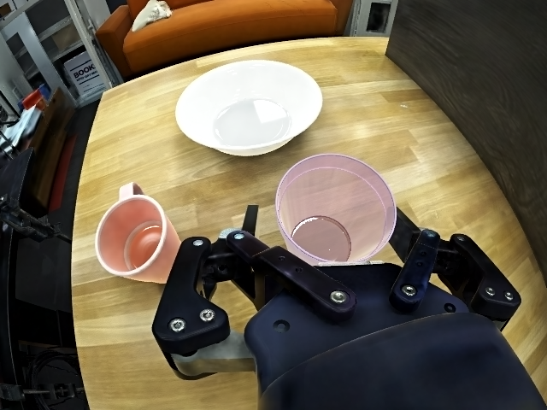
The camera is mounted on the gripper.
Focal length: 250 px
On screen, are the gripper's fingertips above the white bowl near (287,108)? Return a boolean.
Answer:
false
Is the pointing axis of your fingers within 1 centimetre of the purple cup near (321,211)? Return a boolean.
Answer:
false
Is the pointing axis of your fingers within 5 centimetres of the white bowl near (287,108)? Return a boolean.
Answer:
false
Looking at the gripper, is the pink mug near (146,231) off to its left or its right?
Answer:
left
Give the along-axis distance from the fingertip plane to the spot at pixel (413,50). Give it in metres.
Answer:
0.237 metres
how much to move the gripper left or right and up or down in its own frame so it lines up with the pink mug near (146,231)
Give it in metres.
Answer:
left: 0.145 metres, down: 0.028 metres
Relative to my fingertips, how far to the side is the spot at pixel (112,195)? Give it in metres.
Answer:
left: 0.224 metres
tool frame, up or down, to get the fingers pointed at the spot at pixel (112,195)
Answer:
down
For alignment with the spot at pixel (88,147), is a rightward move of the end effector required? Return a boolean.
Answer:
false
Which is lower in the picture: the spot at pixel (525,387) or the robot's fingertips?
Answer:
the spot at pixel (525,387)
